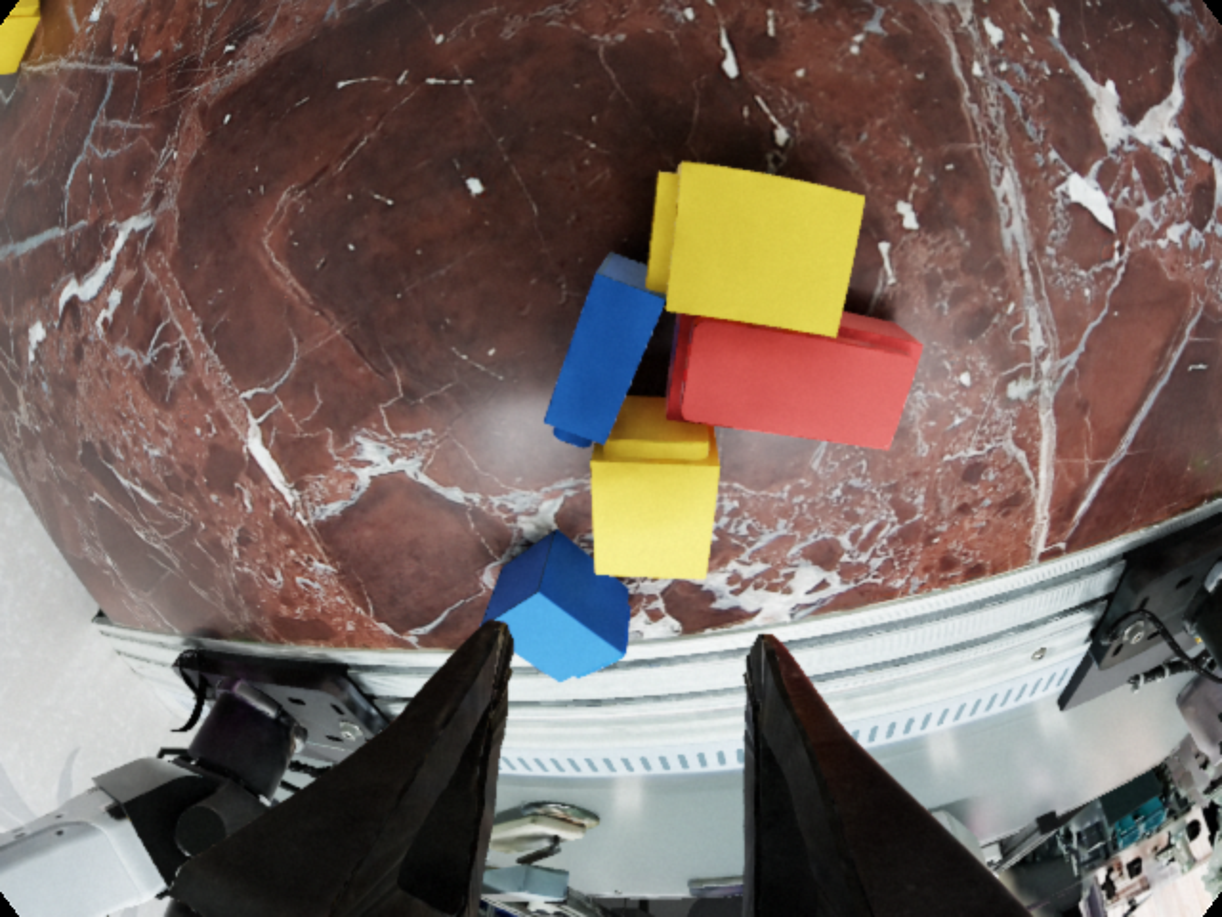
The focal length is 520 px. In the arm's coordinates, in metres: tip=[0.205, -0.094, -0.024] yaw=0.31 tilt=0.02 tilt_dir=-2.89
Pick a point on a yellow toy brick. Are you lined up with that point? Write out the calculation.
Yellow toy brick: pixel (799, 264)
Where the gripper would land: (640, 536)
Gap right in the picture ≈ 0.031 m
Gap up in the picture ≈ 0.073 m
Picture right, in the arm's axes = (cos(yaw), sin(yaw)) = (cos(0.31), sin(0.31)) = (0.952, 0.305)
Picture up, in the arm's axes = (-sin(yaw), cos(yaw)) = (-0.305, 0.952)
Move = gap right · picture right + gap up · picture up = 0.031 · (0.952, 0.305) + 0.073 · (-0.305, 0.952) = (0.007, 0.079) m
Goal = tip + move = (0.205, -0.094) + (0.007, 0.079) = (0.212, -0.015) m
Length of the move = √(0.007² + 0.079²) = 0.079 m
Lined up (within 0.02 m)? 0.079 ≥ 0.02, so no
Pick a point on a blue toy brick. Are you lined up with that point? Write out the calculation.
Blue toy brick: pixel (554, 589)
Where the gripper would land: (640, 536)
Gap right in the picture ≈ -0.026 m
Gap up in the picture ≈ -0.029 m
Picture right, in the arm's axes = (cos(yaw), sin(yaw)) = (cos(0.31), sin(0.31)) = (0.952, 0.305)
Picture up, in the arm's axes = (-sin(yaw), cos(yaw)) = (-0.305, 0.952)
Move = gap right · picture right + gap up · picture up = -0.026 · (0.952, 0.305) + (-0.029) · (-0.305, 0.952) = (-0.016, -0.036) m
Goal = tip + move = (0.205, -0.094) + (-0.016, -0.036) = (0.189, -0.130) m
Length of the move = √((-0.016)² + (-0.036)²) = 0.039 m
Lined up (within 0.02 m)? 0.039 ≥ 0.02, so no
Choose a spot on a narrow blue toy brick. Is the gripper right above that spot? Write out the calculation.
Narrow blue toy brick: pixel (627, 327)
Where the gripper would land: (640, 536)
Gap right in the picture ≈ -0.005 m
Gap up in the picture ≈ 0.056 m
Picture right, in the arm's axes = (cos(yaw), sin(yaw)) = (cos(0.31), sin(0.31)) = (0.952, 0.305)
Picture up, in the arm's axes = (-sin(yaw), cos(yaw)) = (-0.305, 0.952)
Move = gap right · picture right + gap up · picture up = -0.005 · (0.952, 0.305) + 0.056 · (-0.305, 0.952) = (-0.022, 0.052) m
Goal = tip + move = (0.205, -0.094) + (-0.022, 0.052) = (0.183, -0.042) m
Length of the move = √((-0.022)² + 0.052²) = 0.056 m
Lined up (within 0.02 m)? 0.056 ≥ 0.02, so no
